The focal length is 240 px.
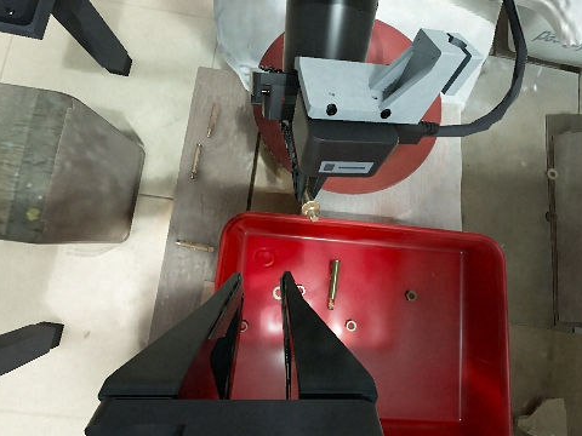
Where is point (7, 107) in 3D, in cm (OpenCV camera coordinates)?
(-35.2, -13.8, 28.8)

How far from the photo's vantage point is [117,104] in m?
0.483

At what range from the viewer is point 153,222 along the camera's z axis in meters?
0.465

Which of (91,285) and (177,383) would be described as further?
(91,285)

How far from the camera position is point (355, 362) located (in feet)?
0.228

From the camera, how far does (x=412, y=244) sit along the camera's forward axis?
309mm

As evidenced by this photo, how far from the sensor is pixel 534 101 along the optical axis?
18.69 inches

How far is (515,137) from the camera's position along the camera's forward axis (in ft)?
1.519

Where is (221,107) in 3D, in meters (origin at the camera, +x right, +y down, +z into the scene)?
(-0.123, -0.196, 0.420)

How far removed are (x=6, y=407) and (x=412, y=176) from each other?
778 millimetres

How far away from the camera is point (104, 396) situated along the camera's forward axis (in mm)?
60

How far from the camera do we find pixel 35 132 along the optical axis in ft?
0.943

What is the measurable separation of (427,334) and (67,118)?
0.532m

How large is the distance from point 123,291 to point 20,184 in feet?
0.805

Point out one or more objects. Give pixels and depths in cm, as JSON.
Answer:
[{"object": "loose bolt", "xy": [332, 298], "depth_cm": 28.7}, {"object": "grey rectangular stool", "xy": [44, 147], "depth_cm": 28.7}]

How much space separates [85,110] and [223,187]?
0.208 m

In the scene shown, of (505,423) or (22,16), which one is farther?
(22,16)

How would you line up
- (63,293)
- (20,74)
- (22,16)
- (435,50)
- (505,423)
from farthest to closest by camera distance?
(20,74) > (63,293) > (22,16) > (505,423) > (435,50)
